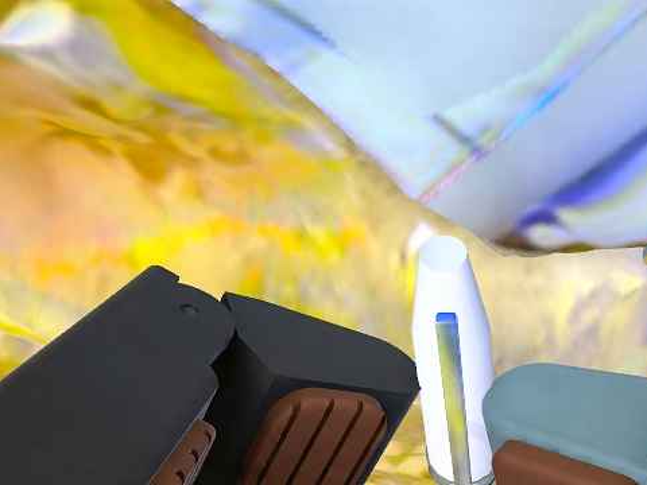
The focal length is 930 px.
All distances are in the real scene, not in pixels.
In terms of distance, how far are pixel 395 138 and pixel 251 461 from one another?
70 mm

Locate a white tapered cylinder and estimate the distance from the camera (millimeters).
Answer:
[450,294], 98 millimeters

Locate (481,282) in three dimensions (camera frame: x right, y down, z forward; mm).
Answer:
(30, 8, 178)

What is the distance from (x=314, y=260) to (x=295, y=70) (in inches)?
1.74

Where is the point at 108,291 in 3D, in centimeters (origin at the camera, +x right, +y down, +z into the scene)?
(-4.2, 1.0, 17.9)

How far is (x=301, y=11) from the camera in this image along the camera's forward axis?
5.39 inches

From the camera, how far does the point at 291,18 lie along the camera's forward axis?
138 millimetres

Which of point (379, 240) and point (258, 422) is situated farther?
point (379, 240)

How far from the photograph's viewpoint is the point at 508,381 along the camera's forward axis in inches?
4.47

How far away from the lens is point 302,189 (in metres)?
0.18

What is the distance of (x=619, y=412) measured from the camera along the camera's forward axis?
0.341ft

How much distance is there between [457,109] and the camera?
151 mm

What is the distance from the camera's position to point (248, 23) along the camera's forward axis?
138 mm

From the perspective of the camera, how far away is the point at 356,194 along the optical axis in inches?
6.94

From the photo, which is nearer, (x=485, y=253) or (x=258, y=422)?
(x=258, y=422)

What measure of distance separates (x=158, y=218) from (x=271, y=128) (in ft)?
0.10

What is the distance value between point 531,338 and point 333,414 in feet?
0.26
